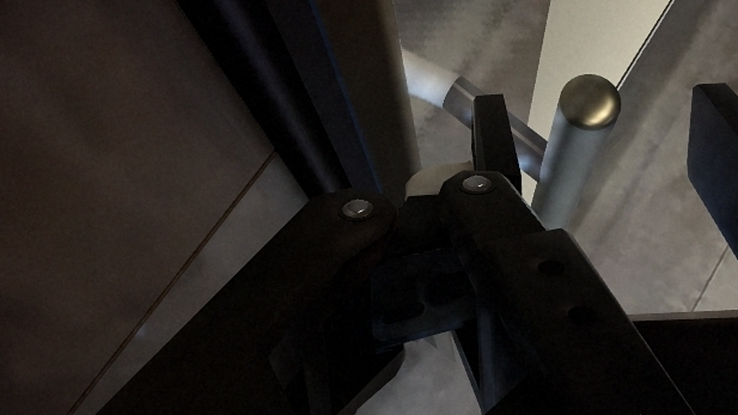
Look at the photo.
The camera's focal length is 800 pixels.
How close are the fingertips to the surface at <321, 144>, distance-wise?
14.1 centimeters.

Left or right: where is the surface at <122, 38> relative to the jaws?
Left.

How far in front of the tool tip does the surface at <122, 38> sit along the approach axis, ignoring sideways offset?
0.8 centimeters.

